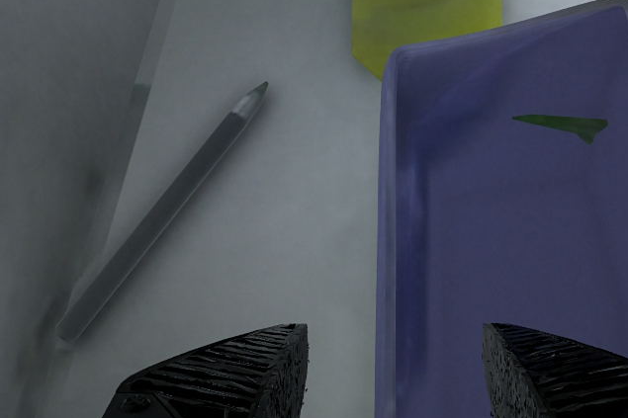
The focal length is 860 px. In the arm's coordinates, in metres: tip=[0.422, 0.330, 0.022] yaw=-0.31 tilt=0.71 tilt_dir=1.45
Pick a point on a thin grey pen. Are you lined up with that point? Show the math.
Thin grey pen: at (66, 327)
Where the gripper would land if it went straight down: (434, 416)
Gap right in the picture: about -0.137 m
Gap up in the picture: about 0.037 m
Picture right, in the arm's axes = (cos(yaw), sin(yaw)) = (cos(-0.31), sin(-0.31)) = (0.952, -0.305)
Picture up, in the arm's axes = (-sin(yaw), cos(yaw)) = (0.305, 0.952)
Move = gap right * picture right + gap up * picture up = -0.137 * (0.952, -0.305) + 0.037 * (0.305, 0.952) = (-0.119, 0.077) m
New position = tip + move = (0.422, 0.330) + (-0.119, 0.077) = (0.303, 0.407) m
Distance to move = sqrt((-0.119)^2 + 0.077^2) = 0.142 m
Lined up (within 0.02 m)? 0.142 >= 0.02, so no
